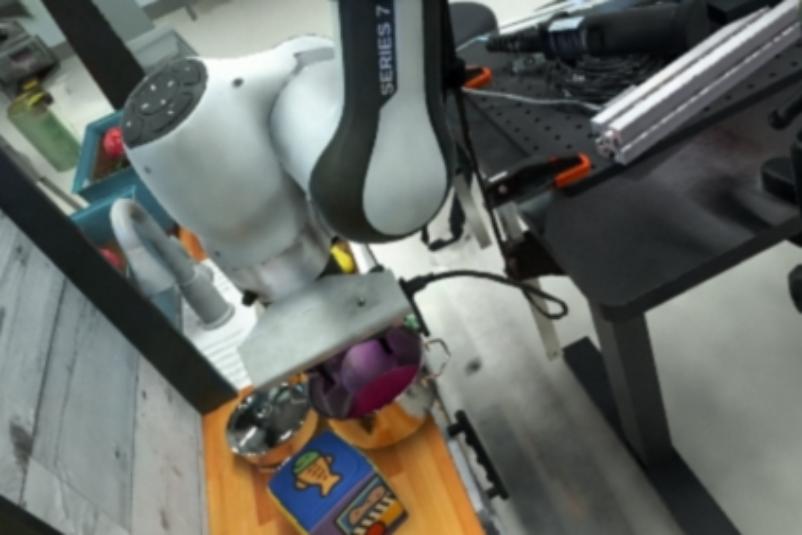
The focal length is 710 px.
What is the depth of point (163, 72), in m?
0.454
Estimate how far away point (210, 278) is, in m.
0.954
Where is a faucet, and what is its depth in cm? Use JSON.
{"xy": [191, 276], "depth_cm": 90.4}
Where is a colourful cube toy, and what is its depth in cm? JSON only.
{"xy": [322, 475], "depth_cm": 58.9}
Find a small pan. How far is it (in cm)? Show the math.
Location: (296, 441)
Edge pixels: (257, 463), (315, 426)
Size in pixels = √((315 - 257)² + (463 - 426)²) = 69 px
Actual size ≈ 6.9 cm
Distance from the camera = focal length · actual size / size in pixels = 710 · 6.9 / 69 = 71.0 cm
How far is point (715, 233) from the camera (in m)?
0.577
